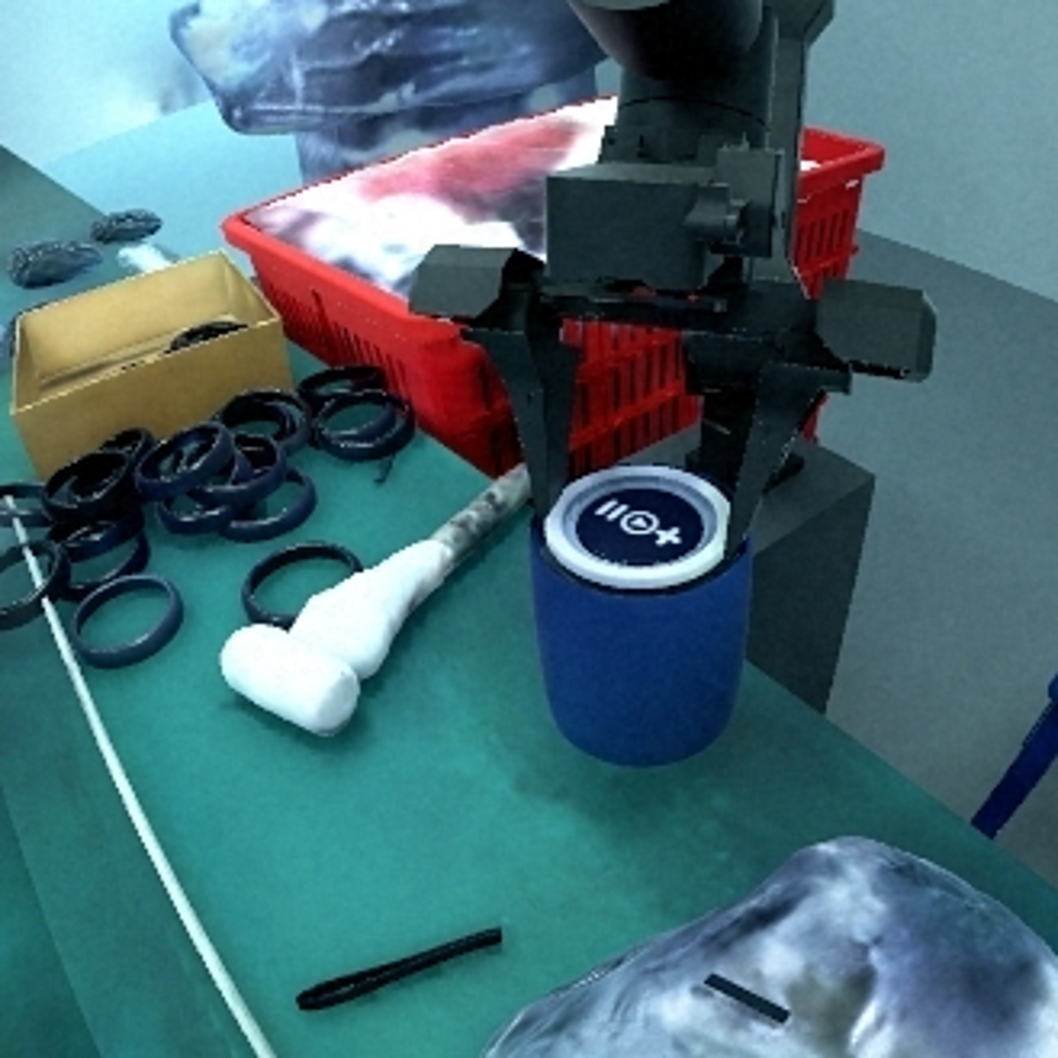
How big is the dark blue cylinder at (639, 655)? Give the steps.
Physical size: about 12.4 cm
Edges: (639, 463), (639, 768)
Size in pixels = 768 - 463 = 305 px
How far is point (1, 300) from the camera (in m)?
1.12
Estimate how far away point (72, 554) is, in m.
0.56
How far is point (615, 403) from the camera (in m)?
0.84
